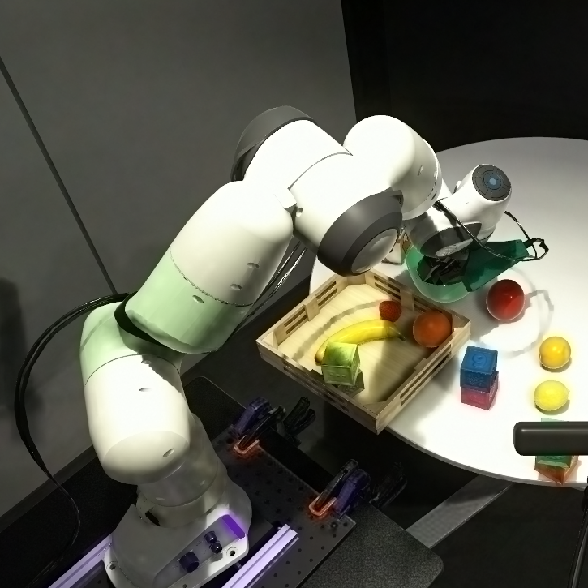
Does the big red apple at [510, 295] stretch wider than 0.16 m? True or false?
false
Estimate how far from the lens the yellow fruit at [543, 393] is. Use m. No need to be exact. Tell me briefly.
1.3 m, roughly.
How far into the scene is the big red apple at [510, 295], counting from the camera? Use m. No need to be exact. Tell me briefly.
I'd estimate 1.4 m.
